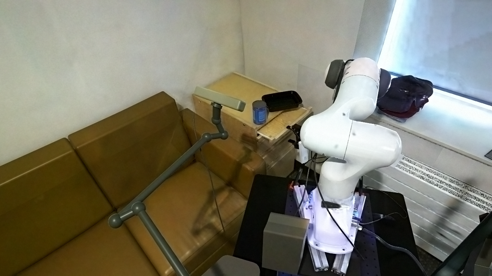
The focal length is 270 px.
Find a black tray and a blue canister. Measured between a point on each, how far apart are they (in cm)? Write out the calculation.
Black tray: at (285, 101), depth ≈ 161.2 cm
Blue canister: at (256, 117), depth ≈ 143.1 cm
Gap across the image ≈ 21.0 cm
Depth gap = 161.2 - 143.1 = 18.1 cm
Straight-line distance = sqrt(gap across the image^2 + depth gap^2) = sqrt(21.0^2 + 18.1^2) = 27.7 cm
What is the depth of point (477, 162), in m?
1.164
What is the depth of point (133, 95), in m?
1.501
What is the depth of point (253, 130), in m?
1.454
